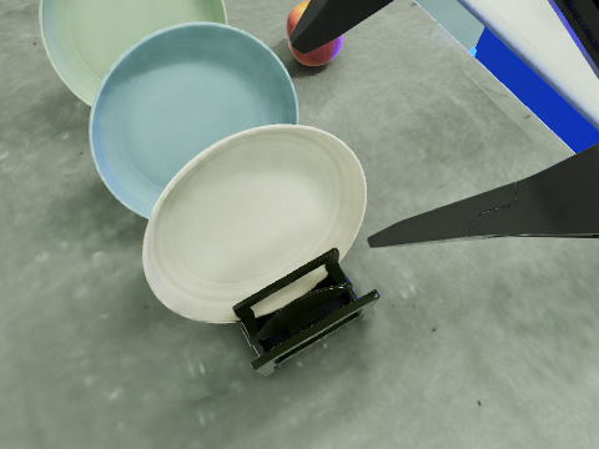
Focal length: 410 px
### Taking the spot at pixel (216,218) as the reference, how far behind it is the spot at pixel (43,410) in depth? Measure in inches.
2.1 inches

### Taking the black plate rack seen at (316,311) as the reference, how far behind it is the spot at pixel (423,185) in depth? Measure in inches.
2.6 inches

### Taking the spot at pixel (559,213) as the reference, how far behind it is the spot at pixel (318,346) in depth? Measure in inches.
11.8 inches

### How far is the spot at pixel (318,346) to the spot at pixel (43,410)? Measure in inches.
10.9 inches

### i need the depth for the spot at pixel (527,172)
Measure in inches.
18.5 inches

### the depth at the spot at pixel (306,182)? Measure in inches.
14.1 inches

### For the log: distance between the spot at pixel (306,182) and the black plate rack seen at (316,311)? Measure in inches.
5.0 inches

